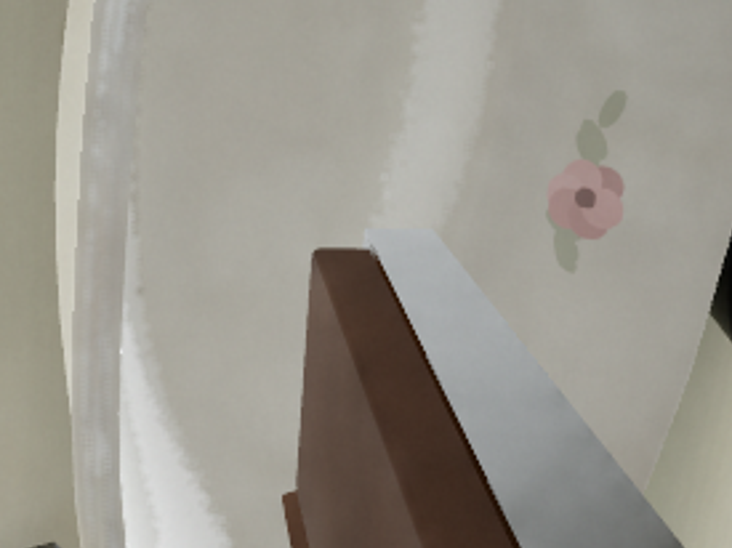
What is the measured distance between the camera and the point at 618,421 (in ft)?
0.79

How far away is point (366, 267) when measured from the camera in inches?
3.02

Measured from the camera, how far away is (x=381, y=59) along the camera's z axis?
18.7 centimetres

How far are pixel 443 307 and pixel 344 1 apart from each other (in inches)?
4.29

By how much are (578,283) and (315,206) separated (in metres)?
0.07

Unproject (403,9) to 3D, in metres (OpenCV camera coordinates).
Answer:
(0.004, -0.033, 0.189)

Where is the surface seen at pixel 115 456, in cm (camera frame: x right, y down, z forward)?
(-1.6, 1.2, 9.2)

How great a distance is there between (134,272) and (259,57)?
0.03 m

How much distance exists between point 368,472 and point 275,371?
4.66 inches

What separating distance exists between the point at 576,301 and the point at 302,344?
0.226 feet

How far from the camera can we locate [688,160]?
0.25m

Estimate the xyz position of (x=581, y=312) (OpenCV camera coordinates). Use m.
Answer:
(0.034, 0.006, 0.240)

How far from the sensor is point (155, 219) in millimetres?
146

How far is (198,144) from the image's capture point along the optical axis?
0.15 meters

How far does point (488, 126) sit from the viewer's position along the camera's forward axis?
0.22 meters

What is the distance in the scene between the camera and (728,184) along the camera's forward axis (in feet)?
0.83

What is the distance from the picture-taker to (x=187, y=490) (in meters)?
0.16

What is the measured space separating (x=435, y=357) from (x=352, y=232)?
126 mm
